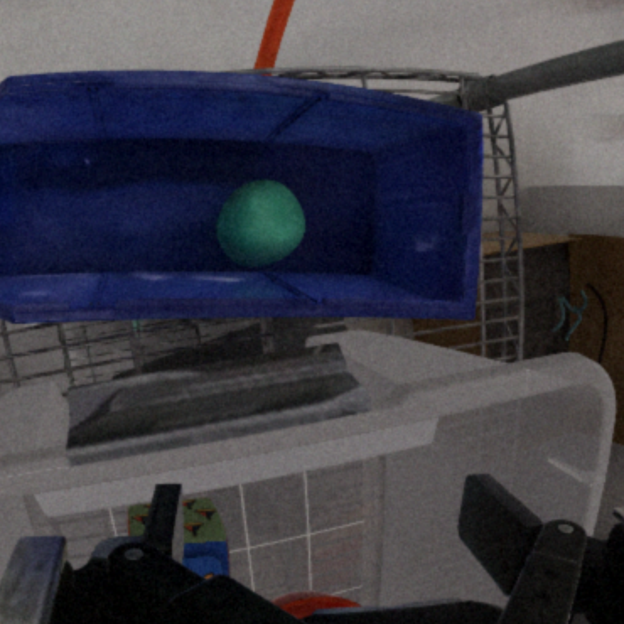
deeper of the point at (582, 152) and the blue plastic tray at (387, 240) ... The point at (582, 152)
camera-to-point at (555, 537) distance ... 4.3 in
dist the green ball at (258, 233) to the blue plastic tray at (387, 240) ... 4.8 in
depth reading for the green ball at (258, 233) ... 14.6 in
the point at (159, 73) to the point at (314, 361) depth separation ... 1.9 in
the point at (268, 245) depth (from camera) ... 14.8 in
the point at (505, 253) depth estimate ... 21.2 in
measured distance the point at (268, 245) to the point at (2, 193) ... 8.3 in
